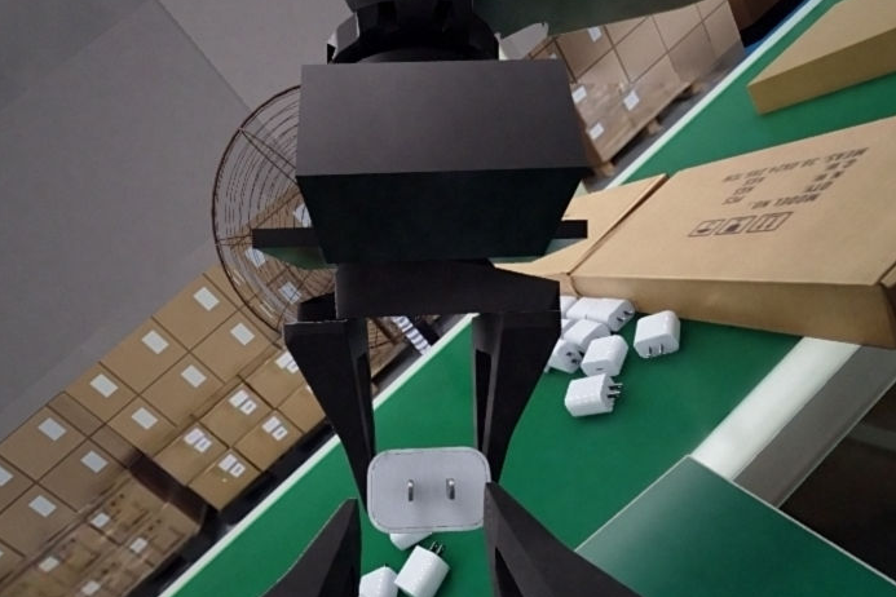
**Question:** how far do I still have to push forward to be even with the brown cardboard box at (795, 266)
(1) 15.0 cm
(2) 26.8 cm
**Answer:** (2) 26.8 cm

**Question:** How far must the end effector move forward until its tips are level with the white charger plug at (415, 495)?
(1) 3.1 cm
(2) 0.8 cm
(3) 1.5 cm
**Answer:** (1) 3.1 cm

**Question:** How far apart are the jaw tips and pixel (394, 463)?
(1) 4.2 cm
(2) 3.0 cm
**Answer:** (1) 4.2 cm

**Question:** What lateral correction lines the TCP up with the brown cardboard box at (795, 266)?
(1) right 32.4 cm
(2) left 32.4 cm
**Answer:** (1) right 32.4 cm

**Question:** Relative to the gripper, how far over to the left or right is pixel (471, 540)?
(1) right 6.3 cm
(2) left 6.3 cm
**Answer:** (1) right 6.3 cm

**Question:** Does the direction the gripper faces take it within 1 cm of the white charger plug at (415, 495)?
(1) No
(2) Yes
**Answer:** (1) No

**Question:** Camera-to-pixel (471, 540) range?
(1) 23.3 cm
(2) 46.8 cm
**Answer:** (2) 46.8 cm

